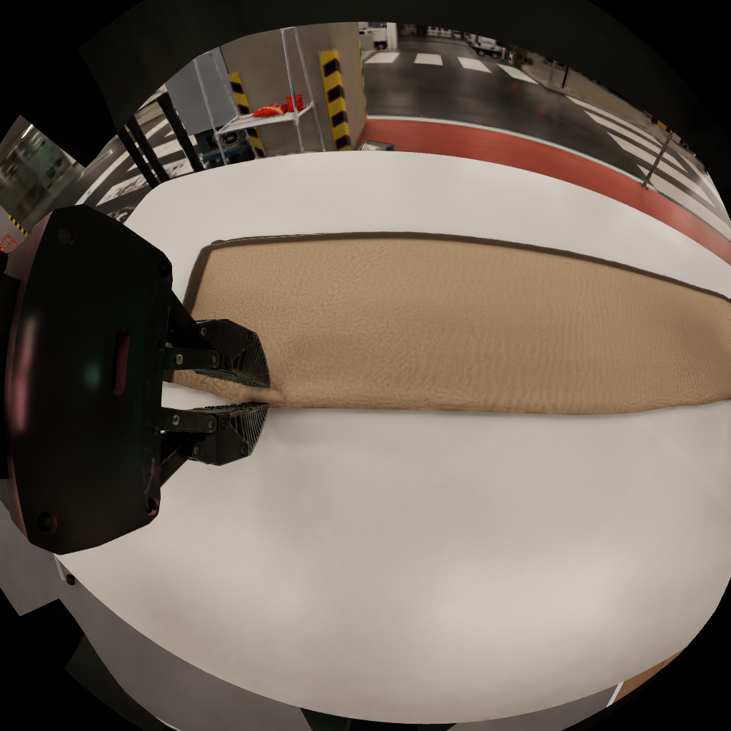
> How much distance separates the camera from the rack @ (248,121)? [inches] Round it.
48
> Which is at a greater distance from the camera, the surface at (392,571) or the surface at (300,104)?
surface at (300,104)
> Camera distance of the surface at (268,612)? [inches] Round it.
6
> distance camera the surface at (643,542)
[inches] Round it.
5
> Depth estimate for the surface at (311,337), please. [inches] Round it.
8
